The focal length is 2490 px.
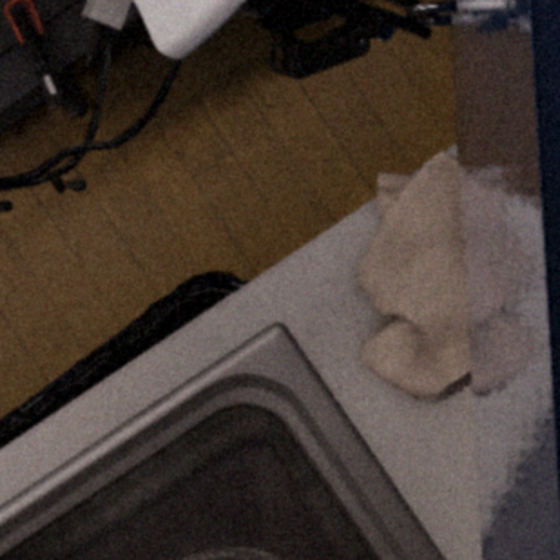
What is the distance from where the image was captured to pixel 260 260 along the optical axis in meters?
3.099

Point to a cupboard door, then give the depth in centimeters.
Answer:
[519,339], 102.0 centimeters

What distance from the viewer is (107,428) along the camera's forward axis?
224.2 cm

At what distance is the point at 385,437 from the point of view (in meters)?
2.232

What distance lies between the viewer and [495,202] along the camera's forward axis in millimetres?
1151

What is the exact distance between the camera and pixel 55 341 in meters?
3.112

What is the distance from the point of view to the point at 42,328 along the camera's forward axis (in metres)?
3.112

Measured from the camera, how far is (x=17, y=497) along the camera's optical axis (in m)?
2.243

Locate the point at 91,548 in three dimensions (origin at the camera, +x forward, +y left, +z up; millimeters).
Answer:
(2371, 179, -255)

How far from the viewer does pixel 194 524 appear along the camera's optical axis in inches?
93.20

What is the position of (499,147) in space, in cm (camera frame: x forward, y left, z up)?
(108.5, -9.6, 5.8)
